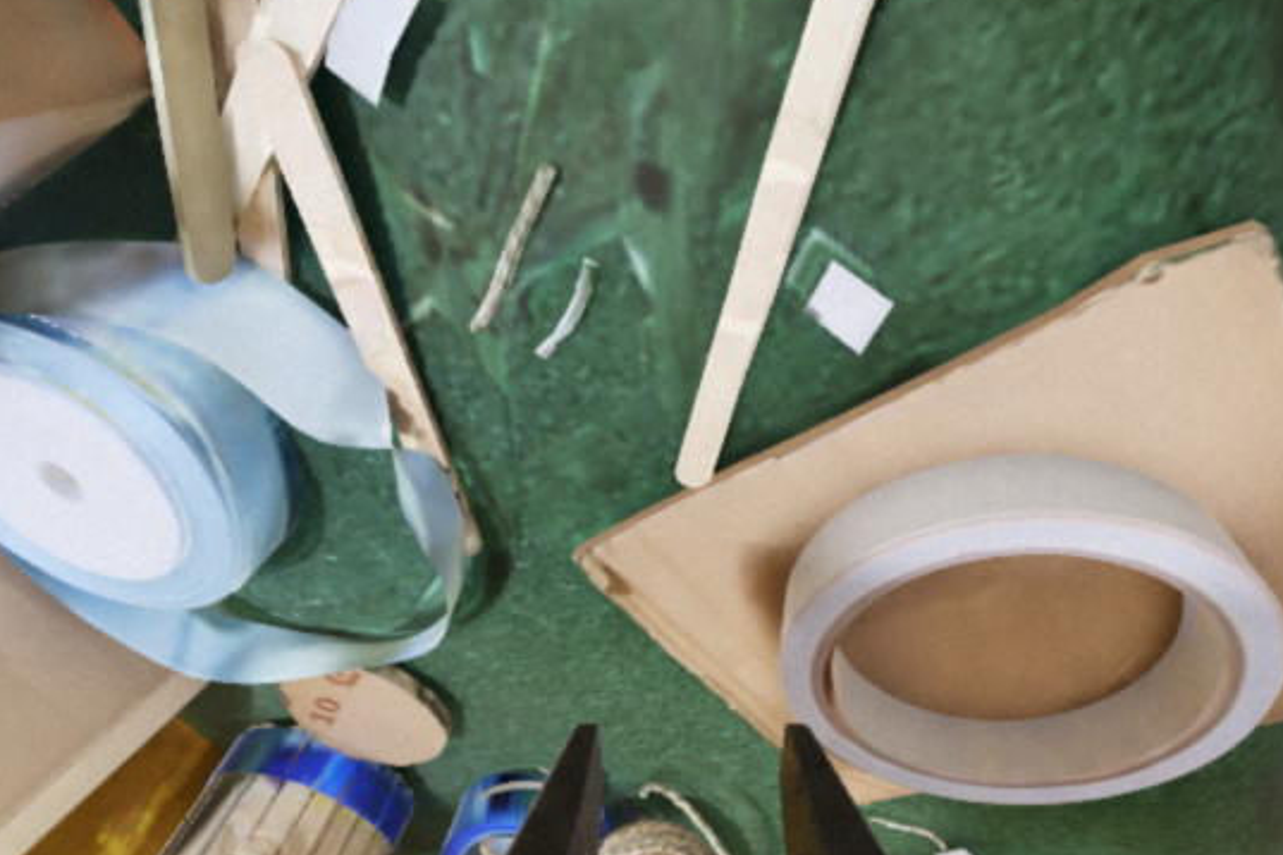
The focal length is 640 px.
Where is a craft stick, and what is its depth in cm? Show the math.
Position in the image: (350, 273)
Edge pixels: (257, 38), (472, 553)
Size in pixels = sqrt((472 - 257)^2 + (553 - 38)^2) = 558 px
True size: about 11.9 cm
Depth = focal length * true size / size in pixels = 640 * 11.9 / 558 = 13.6 cm
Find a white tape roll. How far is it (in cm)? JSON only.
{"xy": [1109, 524], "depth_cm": 11.1}
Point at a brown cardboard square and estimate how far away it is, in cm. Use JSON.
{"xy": [1214, 373], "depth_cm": 11.1}
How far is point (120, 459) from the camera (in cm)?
14.2
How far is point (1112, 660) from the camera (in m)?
0.15
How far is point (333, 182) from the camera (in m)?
0.12
